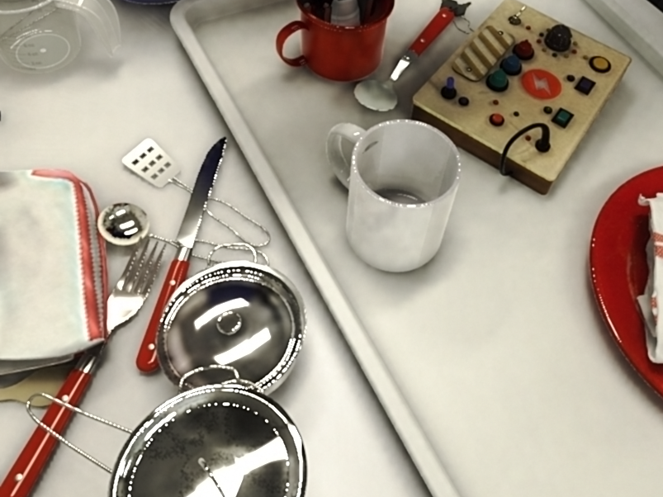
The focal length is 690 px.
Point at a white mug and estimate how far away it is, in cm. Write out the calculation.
Position in the image: (381, 183)
Edges: (391, 120), (401, 271)
Span in the image = √((401 − 391)² + (271 − 120)²) = 151 px
Physical span ≈ 12.1 cm
Depth = focal length × physical span ÷ span in the image = 690 × 12.1 ÷ 151 = 55.3 cm
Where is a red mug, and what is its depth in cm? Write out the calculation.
Position in the image: (334, 49)
Edges: (275, 43), (385, 34)
Span in the image = √((385 − 275)² + (43 − 34)²) = 110 px
Physical span ≈ 10.2 cm
Depth = focal length × physical span ÷ span in the image = 690 × 10.2 ÷ 110 = 64.0 cm
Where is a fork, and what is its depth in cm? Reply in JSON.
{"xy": [36, 461], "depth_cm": 42.9}
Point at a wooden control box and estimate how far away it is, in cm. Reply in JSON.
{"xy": [556, 83], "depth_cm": 66.8}
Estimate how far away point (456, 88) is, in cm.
64.6
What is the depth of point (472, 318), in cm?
53.5
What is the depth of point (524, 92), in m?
0.655
